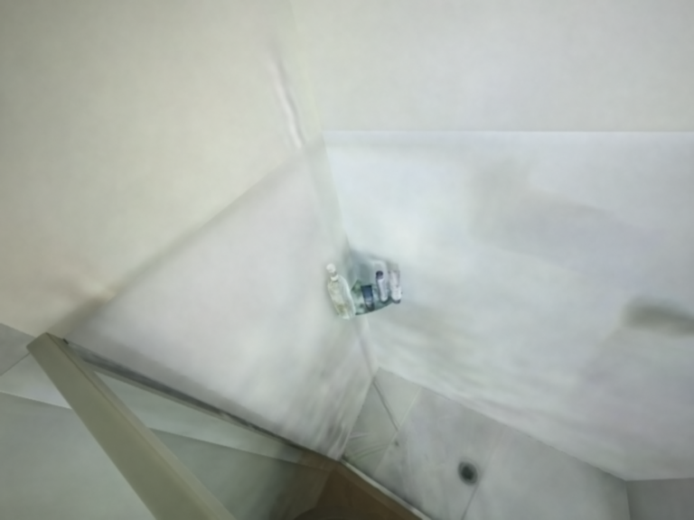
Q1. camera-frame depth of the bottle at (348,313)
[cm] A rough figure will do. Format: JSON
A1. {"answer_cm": 104}

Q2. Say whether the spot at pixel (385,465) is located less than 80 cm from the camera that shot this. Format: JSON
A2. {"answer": false}

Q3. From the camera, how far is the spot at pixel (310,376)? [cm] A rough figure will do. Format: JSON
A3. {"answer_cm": 102}

